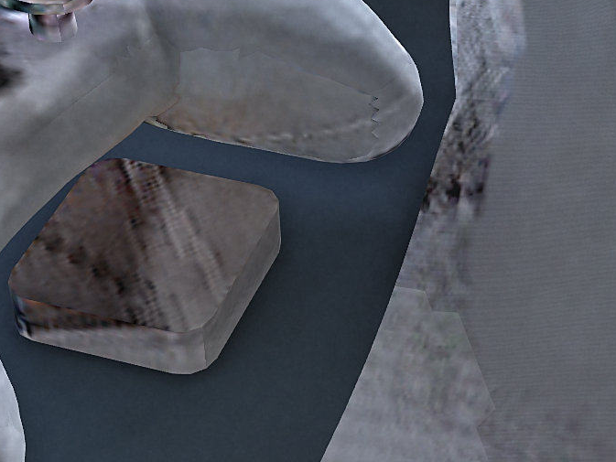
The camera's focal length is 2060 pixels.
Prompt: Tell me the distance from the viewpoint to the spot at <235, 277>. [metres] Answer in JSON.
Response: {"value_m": 0.389}

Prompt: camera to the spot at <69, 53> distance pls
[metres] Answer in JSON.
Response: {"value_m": 0.386}

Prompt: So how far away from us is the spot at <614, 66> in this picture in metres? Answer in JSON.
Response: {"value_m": 0.405}

